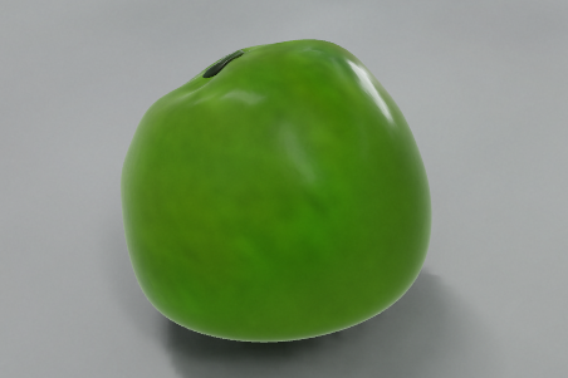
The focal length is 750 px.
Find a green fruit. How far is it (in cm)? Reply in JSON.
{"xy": [303, 191], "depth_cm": 16.3}
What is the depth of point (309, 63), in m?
0.172
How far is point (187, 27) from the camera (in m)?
0.398
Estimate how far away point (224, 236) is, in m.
0.164
